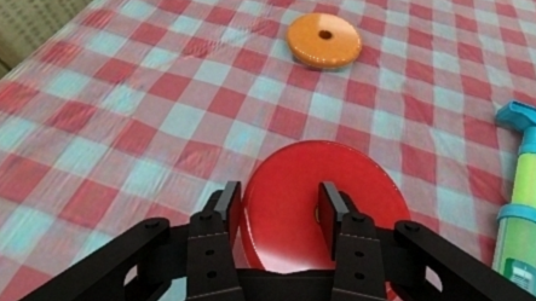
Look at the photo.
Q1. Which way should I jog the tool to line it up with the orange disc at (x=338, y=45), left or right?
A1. Right.

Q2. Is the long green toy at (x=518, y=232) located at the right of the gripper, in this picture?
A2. Yes.

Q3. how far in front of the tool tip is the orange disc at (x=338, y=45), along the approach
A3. 176 millimetres.

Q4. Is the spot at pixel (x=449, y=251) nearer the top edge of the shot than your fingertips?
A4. No.

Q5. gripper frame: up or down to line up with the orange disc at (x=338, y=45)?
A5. Up.

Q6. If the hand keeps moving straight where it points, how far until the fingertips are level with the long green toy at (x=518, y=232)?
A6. 41 millimetres.

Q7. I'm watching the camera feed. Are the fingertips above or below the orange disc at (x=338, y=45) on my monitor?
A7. Below.

